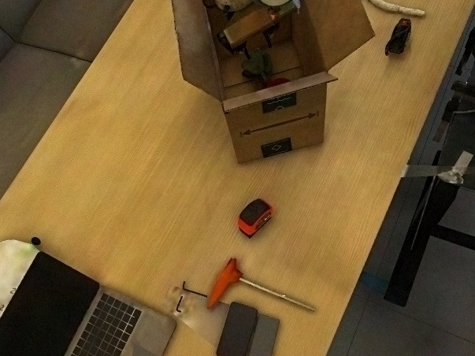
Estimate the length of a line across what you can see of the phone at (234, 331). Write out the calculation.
Physical size ≈ 6.0 cm
Edges: (222, 328), (251, 337)
Size in the image = √((251 − 222)² + (337 − 328)²) = 30 px
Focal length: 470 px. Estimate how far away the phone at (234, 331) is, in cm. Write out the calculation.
Distance = focal length × physical size / size in the image = 470 × 6.0 / 30 = 94.0 cm
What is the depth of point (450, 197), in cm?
152.0
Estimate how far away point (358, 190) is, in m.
1.04
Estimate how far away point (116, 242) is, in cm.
113.5
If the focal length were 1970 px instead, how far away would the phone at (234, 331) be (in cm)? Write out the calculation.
Distance = focal length × physical size / size in the image = 1970 × 6.0 / 30 = 394.0 cm
